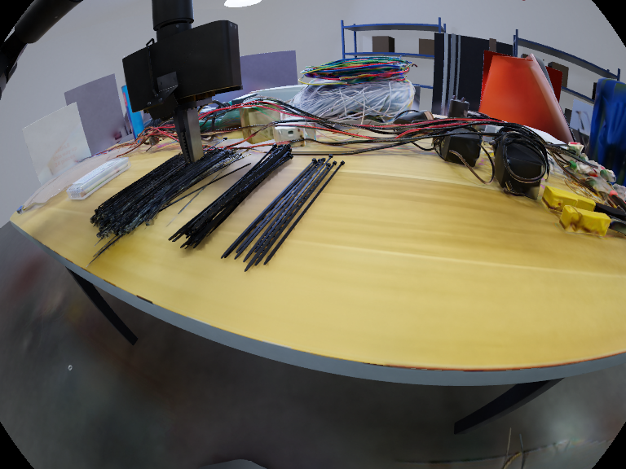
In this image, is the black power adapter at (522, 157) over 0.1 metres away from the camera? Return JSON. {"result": true}
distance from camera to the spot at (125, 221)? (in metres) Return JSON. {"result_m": 0.226}
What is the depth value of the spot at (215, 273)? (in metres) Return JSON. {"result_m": 0.171}
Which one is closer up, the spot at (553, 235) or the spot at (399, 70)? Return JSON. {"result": "spot at (553, 235)"}
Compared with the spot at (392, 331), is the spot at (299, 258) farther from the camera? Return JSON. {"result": true}
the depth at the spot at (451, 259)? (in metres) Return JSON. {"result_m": 0.167}
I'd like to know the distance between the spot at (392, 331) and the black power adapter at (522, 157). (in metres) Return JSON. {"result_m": 0.281}
